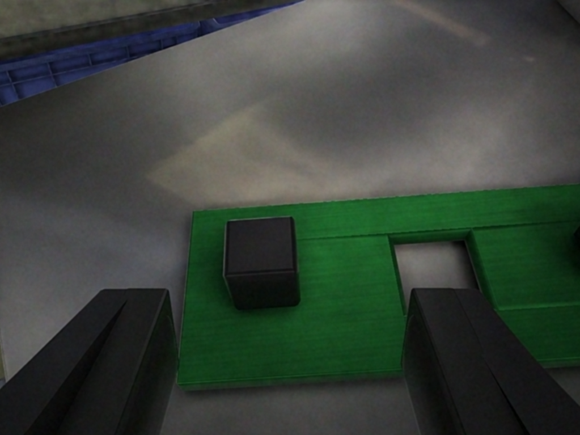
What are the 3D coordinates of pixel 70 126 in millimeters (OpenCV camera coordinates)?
(-103, -42, 226)

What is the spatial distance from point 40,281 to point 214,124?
0.098m

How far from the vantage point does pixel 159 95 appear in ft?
0.774

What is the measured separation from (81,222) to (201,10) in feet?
0.593

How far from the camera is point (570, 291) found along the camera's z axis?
0.154m

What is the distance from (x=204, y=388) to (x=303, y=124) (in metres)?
0.122

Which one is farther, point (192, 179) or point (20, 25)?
point (20, 25)

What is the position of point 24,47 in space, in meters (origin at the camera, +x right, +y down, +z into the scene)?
(-0.150, -0.096, 0.273)

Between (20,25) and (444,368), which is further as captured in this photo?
(20,25)

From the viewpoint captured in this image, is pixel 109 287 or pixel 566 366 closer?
pixel 566 366

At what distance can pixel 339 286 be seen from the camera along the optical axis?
16.0 cm

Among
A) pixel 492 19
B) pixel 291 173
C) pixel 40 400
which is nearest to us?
pixel 40 400

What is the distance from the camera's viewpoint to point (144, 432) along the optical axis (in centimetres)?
7.1

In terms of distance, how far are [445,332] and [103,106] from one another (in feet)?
0.673

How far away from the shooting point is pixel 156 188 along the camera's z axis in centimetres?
20.0

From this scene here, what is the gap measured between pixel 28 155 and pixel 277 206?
0.120 metres

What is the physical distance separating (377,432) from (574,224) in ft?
0.327

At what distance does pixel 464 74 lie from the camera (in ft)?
0.762

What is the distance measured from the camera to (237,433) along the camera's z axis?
0.142m

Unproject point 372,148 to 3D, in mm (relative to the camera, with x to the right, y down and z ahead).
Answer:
(35, -29, 207)

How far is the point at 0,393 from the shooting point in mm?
65

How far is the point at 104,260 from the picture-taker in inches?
7.11

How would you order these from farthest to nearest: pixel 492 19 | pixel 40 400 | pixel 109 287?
pixel 492 19 > pixel 109 287 > pixel 40 400
